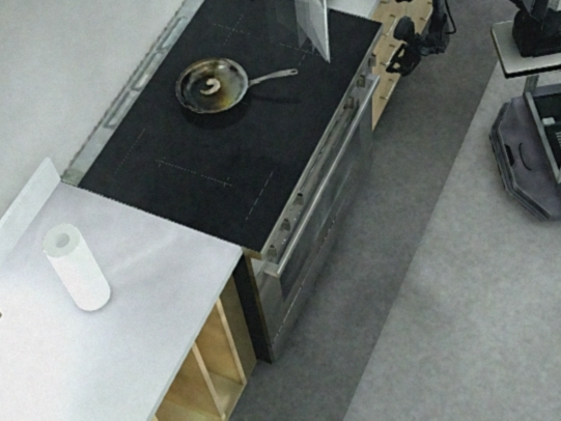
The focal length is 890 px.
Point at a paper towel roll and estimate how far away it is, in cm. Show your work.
Location: (92, 286)
Opposite edges: (60, 277), (93, 257)
Span in the image = sqrt((93 - 60)^2 + (277 - 257)^2) = 39 px
Real span: about 9.2 cm
Depth = focal length * real span / span in the image = 890 * 9.2 / 39 = 209.9 cm
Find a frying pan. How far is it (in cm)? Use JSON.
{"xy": [209, 66], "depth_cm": 271.0}
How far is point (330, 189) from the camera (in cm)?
296.8
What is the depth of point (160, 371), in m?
2.198
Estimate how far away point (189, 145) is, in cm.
257.6
